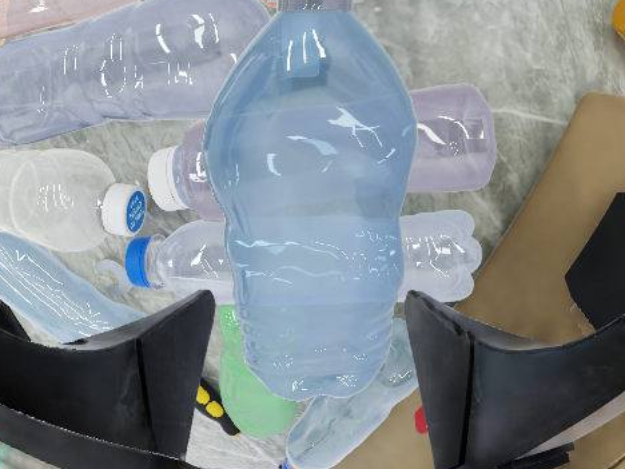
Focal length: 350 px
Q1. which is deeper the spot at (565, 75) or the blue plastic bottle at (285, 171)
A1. The spot at (565, 75) is further away.

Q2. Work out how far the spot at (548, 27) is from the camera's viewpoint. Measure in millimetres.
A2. Roughly 151 millimetres from the viewpoint.

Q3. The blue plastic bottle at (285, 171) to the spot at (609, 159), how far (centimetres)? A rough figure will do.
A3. Around 16 centimetres.

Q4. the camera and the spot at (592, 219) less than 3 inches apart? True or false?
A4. False

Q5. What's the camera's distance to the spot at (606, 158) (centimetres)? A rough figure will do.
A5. It's 13 centimetres away.

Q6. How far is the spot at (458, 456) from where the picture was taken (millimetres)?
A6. I'd say 87 millimetres.

